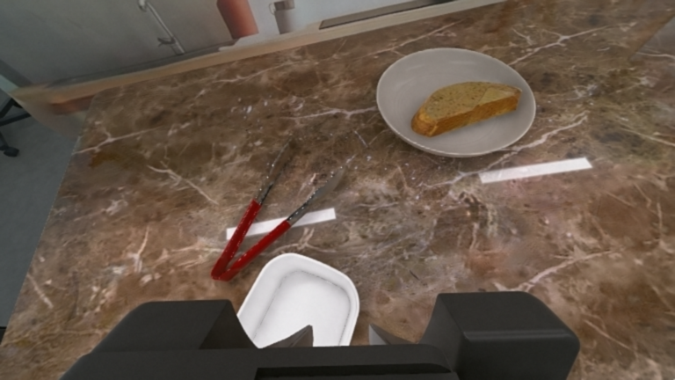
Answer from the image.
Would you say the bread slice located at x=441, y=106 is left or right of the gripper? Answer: Right
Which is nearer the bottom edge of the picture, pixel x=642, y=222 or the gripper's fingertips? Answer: The gripper's fingertips
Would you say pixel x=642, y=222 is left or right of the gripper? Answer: Right
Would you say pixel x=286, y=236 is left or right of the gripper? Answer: Left
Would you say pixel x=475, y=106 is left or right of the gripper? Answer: Right
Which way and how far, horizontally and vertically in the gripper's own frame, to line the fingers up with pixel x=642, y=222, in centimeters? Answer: Right: 40.1 centimeters / down: 2.3 centimeters
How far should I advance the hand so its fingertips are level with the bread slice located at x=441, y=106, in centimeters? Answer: ~31.0 centimeters
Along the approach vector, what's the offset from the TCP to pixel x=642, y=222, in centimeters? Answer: ~17.5 centimeters
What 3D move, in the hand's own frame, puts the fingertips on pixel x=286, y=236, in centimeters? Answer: Left: 7.6 centimeters / down: 5.6 centimeters / forward: 19.9 centimeters
